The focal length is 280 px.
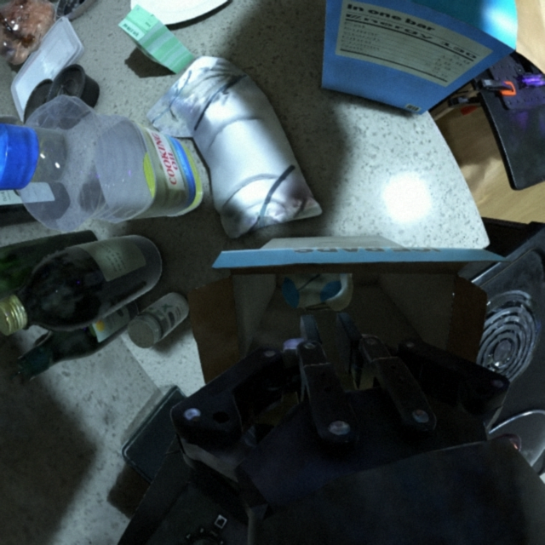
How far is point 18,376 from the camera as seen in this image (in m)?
0.228

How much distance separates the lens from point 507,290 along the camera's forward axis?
28.9 cm

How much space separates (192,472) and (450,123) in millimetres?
1518

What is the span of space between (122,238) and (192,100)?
20.7 cm

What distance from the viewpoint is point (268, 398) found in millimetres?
120

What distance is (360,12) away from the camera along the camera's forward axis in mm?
131

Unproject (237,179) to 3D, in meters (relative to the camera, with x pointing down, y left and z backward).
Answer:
(-0.110, 0.042, -0.312)

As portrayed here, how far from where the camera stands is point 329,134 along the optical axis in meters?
0.321

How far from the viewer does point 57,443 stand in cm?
22.8

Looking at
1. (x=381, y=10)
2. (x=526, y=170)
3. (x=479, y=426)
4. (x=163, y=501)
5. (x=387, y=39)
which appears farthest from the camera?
(x=526, y=170)

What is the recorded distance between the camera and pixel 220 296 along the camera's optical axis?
0.531 feet

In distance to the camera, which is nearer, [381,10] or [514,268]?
[381,10]

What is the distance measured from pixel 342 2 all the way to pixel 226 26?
0.271 m

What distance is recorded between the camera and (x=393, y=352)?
0.402 feet

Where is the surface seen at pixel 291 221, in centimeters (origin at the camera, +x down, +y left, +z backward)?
(-6.6, -2.5, -35.4)

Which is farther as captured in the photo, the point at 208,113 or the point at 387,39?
the point at 208,113

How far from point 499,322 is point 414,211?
0.662ft
